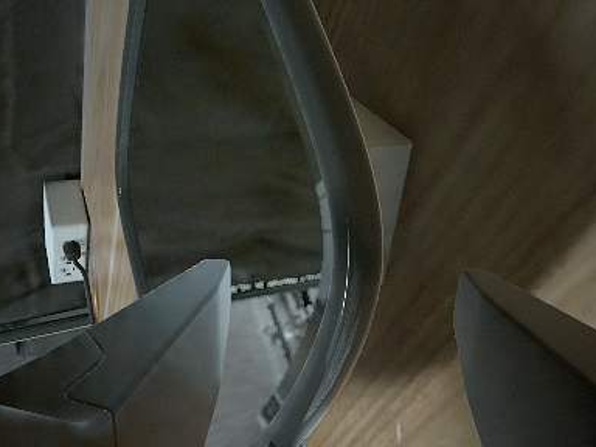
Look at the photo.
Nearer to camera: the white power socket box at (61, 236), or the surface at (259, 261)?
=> the surface at (259, 261)
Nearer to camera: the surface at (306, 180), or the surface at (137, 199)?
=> the surface at (306, 180)
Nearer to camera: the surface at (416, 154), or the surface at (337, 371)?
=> the surface at (337, 371)
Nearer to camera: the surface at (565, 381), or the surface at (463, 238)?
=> the surface at (565, 381)
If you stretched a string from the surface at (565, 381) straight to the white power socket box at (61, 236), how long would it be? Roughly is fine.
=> roughly 32in
